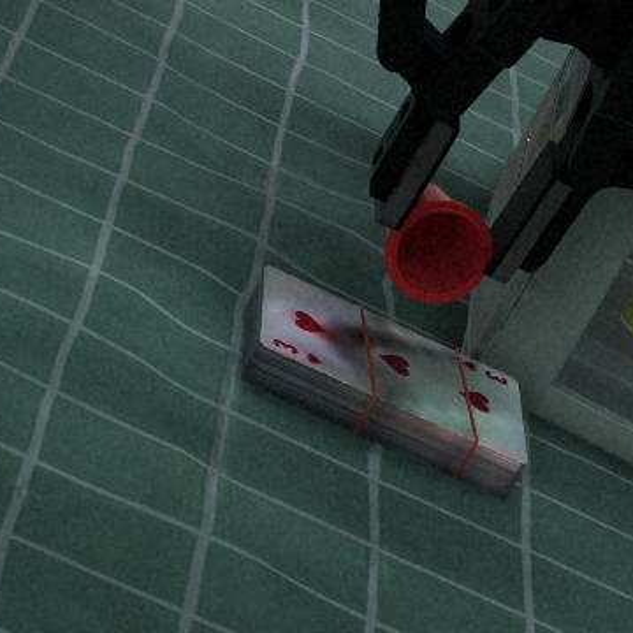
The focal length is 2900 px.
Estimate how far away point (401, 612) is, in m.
0.737
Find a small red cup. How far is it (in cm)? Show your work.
Position in the image: (429, 264)
Edge pixels: (399, 288), (476, 211)
Apparent size = √((476 − 399)² + (288 − 211)²) = 109 px
Actual size ≈ 3.0 cm
Depth = focal length × actual size / apparent size = 2900 × 3.0 / 109 = 79.8 cm
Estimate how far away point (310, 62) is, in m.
1.068
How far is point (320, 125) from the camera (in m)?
1.015
